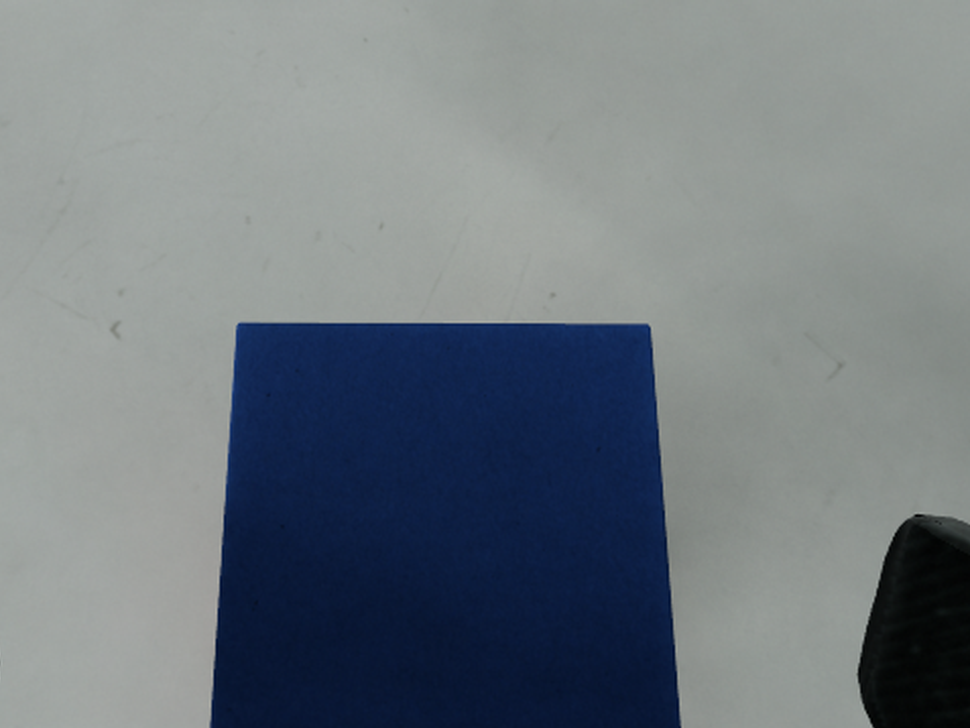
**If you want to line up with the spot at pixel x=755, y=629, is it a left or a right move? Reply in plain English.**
Relative to my fingers, the spot at pixel x=755, y=629 is on my right.

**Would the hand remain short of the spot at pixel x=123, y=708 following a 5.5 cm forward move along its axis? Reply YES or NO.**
YES

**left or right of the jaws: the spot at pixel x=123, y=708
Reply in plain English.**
Compared with the jaws, the spot at pixel x=123, y=708 is off to the left.

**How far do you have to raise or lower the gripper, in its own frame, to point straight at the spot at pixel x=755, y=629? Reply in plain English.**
On the wrist cam picture, the spot at pixel x=755, y=629 is away from where the fingers aim, vertically, by 9.8 cm down.

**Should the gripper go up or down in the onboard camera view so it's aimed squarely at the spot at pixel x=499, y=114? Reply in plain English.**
Pointing the TCP at the spot at pixel x=499, y=114 means moving it in the image up.

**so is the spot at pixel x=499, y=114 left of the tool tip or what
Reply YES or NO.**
NO

